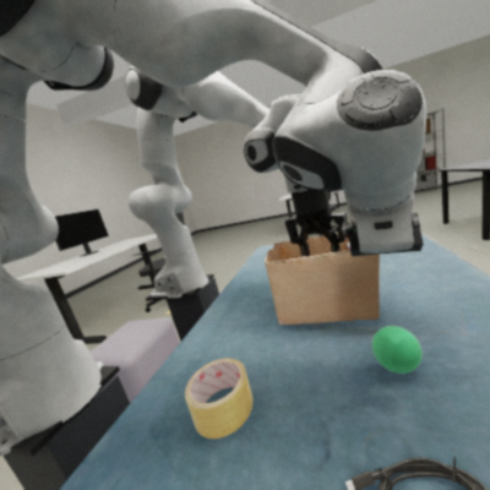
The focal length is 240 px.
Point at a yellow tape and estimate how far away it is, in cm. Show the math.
Position in the image: (224, 413)
Edges: (188, 408), (249, 388)
Size in pixels = √((249 - 188)² + (408 - 388)²) = 64 px
True size ≈ 8.7 cm
Distance = focal length × true size / size in pixels = 240 × 8.7 / 64 = 32.6 cm
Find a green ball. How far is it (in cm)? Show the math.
Position in the image: (403, 348)
Edges: (381, 364), (412, 334)
Size in pixels = √((412 - 381)² + (364 - 334)²) = 43 px
True size ≈ 6.3 cm
Distance = focal length × true size / size in pixels = 240 × 6.3 / 43 = 35.2 cm
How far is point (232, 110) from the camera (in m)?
0.604
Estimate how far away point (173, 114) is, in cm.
70.8
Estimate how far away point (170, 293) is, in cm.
86.6
